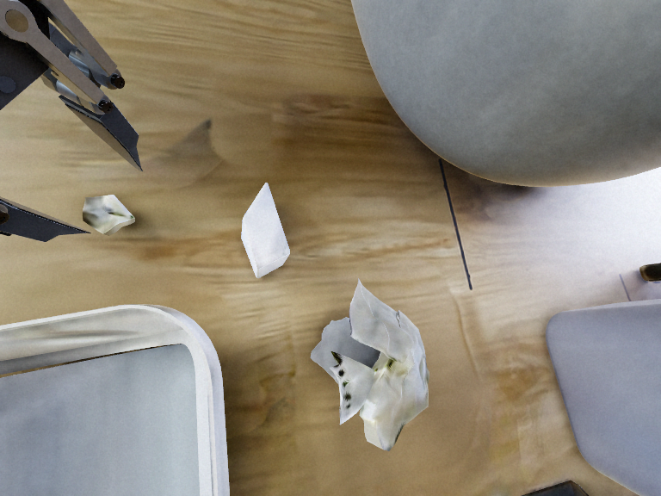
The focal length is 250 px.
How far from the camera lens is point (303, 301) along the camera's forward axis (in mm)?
281

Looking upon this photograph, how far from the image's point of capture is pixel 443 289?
327 mm

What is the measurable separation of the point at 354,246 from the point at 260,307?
0.439 ft

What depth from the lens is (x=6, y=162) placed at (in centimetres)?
24.9

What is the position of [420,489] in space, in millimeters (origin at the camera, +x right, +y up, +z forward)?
(95, -254, 259)

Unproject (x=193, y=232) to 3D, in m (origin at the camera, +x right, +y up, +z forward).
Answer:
(-0.152, 0.018, 0.273)

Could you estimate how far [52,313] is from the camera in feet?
0.743

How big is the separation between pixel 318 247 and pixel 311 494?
246mm

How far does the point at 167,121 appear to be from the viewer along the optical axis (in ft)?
0.981

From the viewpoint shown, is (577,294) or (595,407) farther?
(577,294)

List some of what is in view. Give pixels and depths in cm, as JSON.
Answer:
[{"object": "crumpled scrap", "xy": [375, 359], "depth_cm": 21.1}, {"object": "small rubbish scrap", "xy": [112, 211], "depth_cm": 24.0}]

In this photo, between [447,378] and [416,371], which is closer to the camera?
[416,371]

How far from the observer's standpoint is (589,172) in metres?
0.284

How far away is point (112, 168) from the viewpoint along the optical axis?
0.271m

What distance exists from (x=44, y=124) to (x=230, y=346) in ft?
1.028

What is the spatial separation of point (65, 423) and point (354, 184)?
364mm

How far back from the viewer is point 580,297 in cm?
37.9

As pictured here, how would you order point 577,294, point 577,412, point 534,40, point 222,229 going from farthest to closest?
point 577,294 > point 577,412 > point 222,229 > point 534,40
